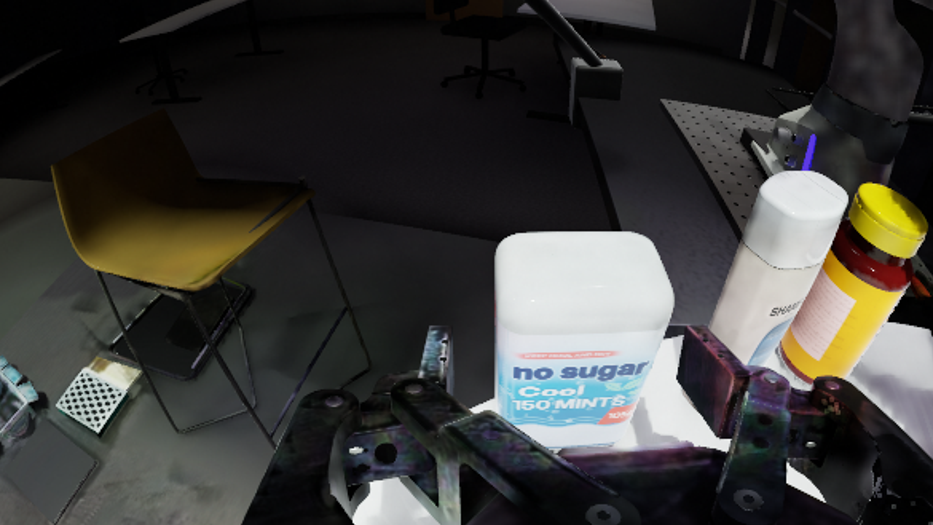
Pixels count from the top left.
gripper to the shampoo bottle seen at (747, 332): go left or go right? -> right
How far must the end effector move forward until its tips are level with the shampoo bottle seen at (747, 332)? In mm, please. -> approximately 11mm
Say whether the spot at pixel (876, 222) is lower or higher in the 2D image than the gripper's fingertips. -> higher
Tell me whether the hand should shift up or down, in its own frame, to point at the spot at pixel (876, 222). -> up
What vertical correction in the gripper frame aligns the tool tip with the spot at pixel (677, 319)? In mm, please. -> down by 86mm
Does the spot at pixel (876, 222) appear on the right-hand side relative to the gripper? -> yes
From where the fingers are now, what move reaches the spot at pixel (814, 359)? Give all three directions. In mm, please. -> right by 147mm; down by 32mm; forward by 39mm
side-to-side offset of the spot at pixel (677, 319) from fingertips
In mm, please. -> right by 150mm
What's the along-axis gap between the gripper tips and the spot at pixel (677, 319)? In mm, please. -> approximately 229mm
